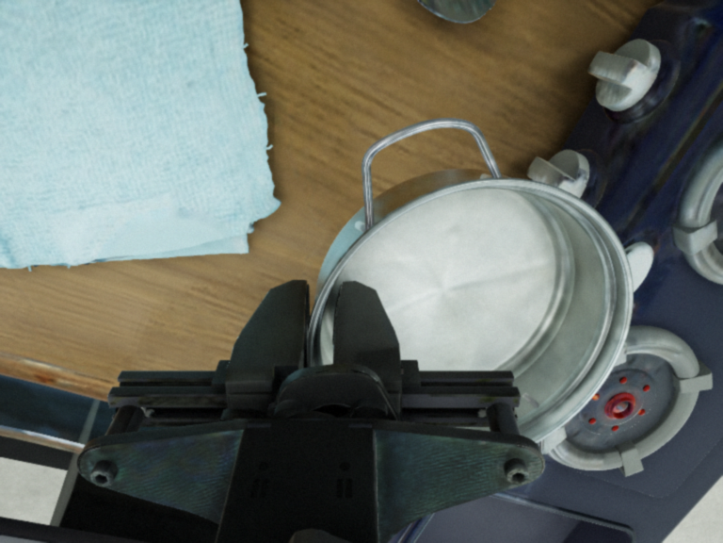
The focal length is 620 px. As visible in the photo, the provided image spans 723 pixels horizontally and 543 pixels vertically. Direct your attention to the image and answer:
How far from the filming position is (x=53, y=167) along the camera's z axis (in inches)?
9.44

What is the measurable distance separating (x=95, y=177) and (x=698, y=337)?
270mm

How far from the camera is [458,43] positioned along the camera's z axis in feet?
0.821

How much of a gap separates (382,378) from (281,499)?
4.1 centimetres

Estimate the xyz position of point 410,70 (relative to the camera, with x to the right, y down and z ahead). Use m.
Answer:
(0.020, -0.082, 0.252)

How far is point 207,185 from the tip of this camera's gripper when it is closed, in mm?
90

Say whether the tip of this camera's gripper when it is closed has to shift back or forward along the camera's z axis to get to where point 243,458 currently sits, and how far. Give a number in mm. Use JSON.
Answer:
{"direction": "back", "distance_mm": 71}

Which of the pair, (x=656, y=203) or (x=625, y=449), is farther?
(x=625, y=449)

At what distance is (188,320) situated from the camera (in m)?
0.287

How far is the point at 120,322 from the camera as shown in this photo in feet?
0.925

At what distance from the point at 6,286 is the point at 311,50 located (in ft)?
0.534

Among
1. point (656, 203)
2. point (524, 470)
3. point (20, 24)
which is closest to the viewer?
point (524, 470)

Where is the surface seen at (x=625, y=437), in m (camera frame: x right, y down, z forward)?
(0.129, 0.081, 0.302)

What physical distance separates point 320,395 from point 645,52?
18.4cm

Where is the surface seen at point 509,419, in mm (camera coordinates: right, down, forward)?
(35, 35, 148)

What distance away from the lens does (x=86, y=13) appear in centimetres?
21.8

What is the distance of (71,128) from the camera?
235mm

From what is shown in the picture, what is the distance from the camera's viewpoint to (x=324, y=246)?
0.924ft

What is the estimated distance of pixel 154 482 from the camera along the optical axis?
14.1 centimetres

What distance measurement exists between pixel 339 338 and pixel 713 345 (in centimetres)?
20.9

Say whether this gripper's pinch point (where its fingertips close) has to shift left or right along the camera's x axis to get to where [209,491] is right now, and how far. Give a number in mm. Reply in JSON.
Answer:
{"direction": "left", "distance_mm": 23}

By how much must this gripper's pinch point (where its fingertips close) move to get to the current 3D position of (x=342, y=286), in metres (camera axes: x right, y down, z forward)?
(0.006, -0.008, -0.008)

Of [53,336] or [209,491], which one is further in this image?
[53,336]

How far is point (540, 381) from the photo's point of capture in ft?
0.712

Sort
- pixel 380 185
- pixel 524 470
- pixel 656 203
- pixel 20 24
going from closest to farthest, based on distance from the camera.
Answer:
1. pixel 524 470
2. pixel 20 24
3. pixel 656 203
4. pixel 380 185

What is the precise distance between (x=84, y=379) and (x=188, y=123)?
0.136 meters

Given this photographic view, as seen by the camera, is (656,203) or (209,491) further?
(656,203)
